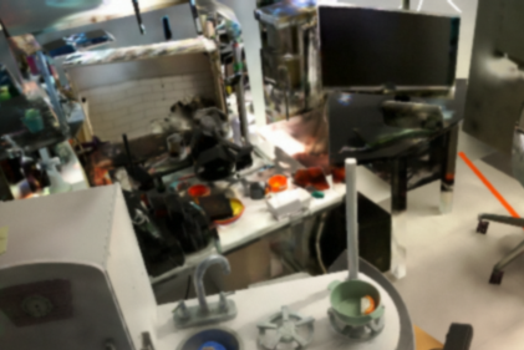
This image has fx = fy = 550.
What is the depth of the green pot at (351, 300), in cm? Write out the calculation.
Real span ≈ 11.8 cm
Opposite edges: (331, 305), (380, 297)
Span in pixels = √((380 − 331)² + (305 − 297)²) = 50 px
Distance = focal length × real span / span in pixels = 550 × 11.8 / 50 = 129.8 cm
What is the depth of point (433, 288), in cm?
260.3
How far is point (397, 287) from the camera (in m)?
2.62
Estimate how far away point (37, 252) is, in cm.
101.4
